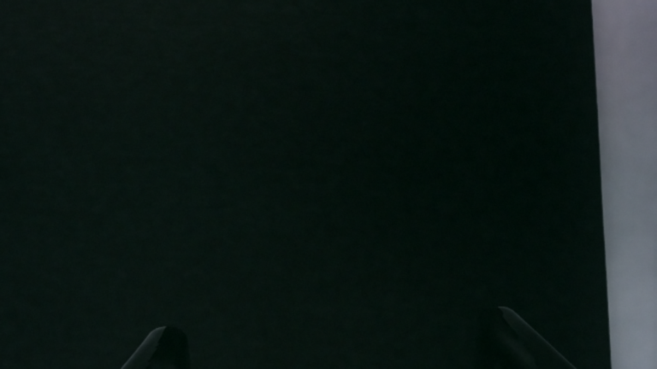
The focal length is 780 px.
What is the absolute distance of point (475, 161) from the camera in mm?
202

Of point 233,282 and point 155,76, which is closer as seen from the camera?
point 233,282

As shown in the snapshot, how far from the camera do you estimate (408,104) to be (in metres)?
0.208

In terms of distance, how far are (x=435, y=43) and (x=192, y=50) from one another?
6.7cm

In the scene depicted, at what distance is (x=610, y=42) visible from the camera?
21.6 cm

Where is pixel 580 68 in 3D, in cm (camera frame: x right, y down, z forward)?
(6.8, -3.1, 21.0)

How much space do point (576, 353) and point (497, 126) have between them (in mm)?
61

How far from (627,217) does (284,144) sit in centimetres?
9.0

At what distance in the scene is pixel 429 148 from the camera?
0.667 ft

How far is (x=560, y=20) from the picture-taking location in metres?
0.216

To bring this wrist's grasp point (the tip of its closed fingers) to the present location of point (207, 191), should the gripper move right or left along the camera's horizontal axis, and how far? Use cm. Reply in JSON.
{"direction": "left", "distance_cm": 3.2}

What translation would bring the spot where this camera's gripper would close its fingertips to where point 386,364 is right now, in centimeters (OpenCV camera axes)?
(1.3, 1.4, 6.0)

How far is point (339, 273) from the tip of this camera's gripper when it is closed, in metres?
0.068

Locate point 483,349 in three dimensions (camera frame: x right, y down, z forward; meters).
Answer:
(0.023, 0.024, 0.112)

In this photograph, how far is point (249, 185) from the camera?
0.658 feet

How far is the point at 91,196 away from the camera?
0.200 m

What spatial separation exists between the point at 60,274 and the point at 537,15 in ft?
0.476

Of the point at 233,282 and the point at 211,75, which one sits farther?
the point at 211,75

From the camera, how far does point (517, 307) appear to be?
187mm

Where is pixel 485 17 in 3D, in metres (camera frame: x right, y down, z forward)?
(0.044, -0.047, 0.217)

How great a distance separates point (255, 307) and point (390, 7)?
0.305 feet

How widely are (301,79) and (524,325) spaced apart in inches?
4.62

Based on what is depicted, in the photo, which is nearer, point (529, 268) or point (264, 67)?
point (529, 268)

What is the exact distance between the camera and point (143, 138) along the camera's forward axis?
8.11 inches
